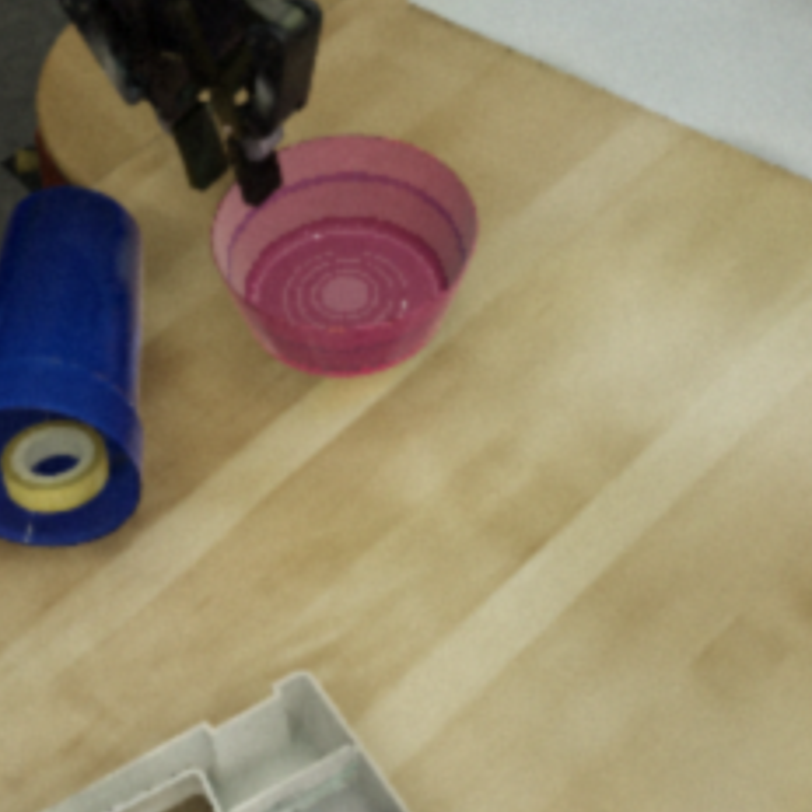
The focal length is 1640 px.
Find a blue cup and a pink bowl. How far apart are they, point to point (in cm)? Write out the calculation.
Blue cup: at (64, 337), depth ≈ 67.5 cm
Pink bowl: at (362, 253), depth ≈ 78.2 cm
Offset across the image ≈ 14.6 cm
Depth offset = 78.2 - 67.5 = 10.7 cm
Distance = √(offset across the image² + depth offset²) = √(14.6² + 10.7²) = 18.1 cm
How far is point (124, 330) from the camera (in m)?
0.702
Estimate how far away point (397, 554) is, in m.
0.697
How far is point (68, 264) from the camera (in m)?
0.704
